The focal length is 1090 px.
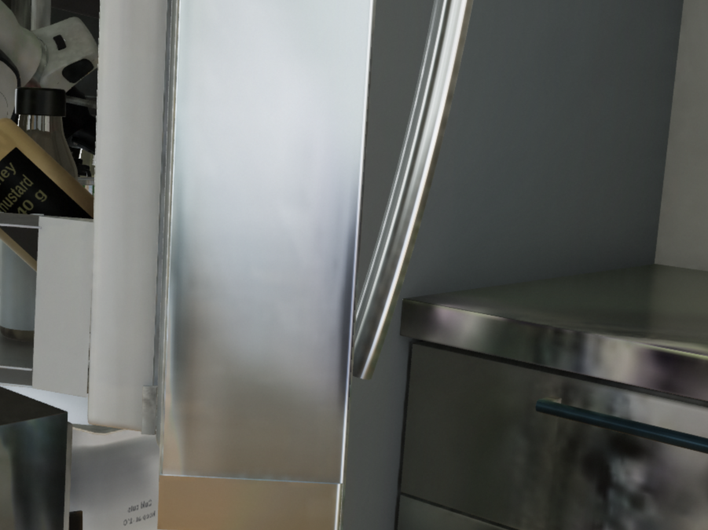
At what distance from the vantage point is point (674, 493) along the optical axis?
0.971m

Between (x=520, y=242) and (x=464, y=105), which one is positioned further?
(x=520, y=242)

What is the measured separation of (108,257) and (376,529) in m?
0.629

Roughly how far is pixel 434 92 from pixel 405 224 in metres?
0.071

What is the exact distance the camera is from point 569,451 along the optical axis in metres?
1.033

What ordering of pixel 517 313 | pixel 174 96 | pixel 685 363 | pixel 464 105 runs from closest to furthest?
pixel 174 96 < pixel 685 363 < pixel 517 313 < pixel 464 105

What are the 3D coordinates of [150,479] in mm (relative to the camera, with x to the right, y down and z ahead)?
(-182, 192, 978)

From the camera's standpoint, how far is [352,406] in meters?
1.078

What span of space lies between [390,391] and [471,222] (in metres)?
0.215

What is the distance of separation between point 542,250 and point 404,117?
34.7 cm

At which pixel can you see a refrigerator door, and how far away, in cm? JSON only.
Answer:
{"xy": [250, 74], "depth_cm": 55.1}

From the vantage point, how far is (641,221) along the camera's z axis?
1.572 meters

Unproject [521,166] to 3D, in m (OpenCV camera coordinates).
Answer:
(0.195, -0.114, 1.278)

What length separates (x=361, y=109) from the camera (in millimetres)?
555

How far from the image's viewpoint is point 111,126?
59.2 centimetres

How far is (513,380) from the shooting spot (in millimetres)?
1065

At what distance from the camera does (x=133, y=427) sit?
24.20 inches

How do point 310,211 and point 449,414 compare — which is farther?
point 449,414
